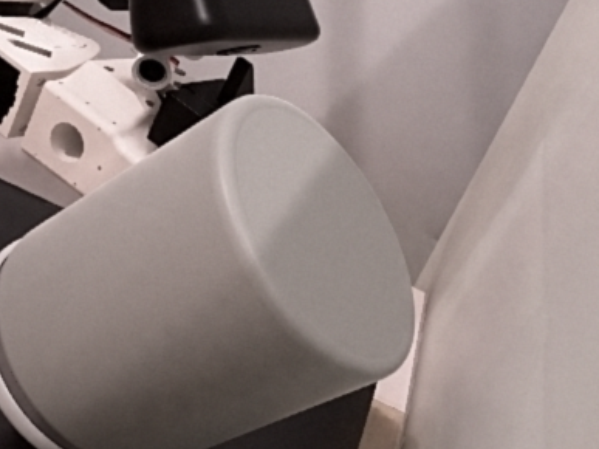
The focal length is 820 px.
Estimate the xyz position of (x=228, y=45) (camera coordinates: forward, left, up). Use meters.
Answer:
(0.300, 0.023, 0.062)

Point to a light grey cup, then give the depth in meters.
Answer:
[212,277], 0.212 meters

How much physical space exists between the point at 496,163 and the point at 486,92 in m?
0.075

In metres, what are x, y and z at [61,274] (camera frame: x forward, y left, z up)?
(0.240, 0.062, -0.014)

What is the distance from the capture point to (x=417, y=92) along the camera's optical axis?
529 mm

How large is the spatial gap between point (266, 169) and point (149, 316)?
5.0 cm

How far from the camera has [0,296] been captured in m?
0.254

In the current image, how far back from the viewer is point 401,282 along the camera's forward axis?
272 mm

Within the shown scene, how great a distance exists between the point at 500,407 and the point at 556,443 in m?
0.055

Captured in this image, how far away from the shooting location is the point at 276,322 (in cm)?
21.0

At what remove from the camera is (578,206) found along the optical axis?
248mm

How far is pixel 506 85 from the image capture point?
51.3 cm

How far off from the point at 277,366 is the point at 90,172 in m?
0.141

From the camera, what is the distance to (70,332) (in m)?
0.236

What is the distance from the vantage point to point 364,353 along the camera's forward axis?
23.0cm
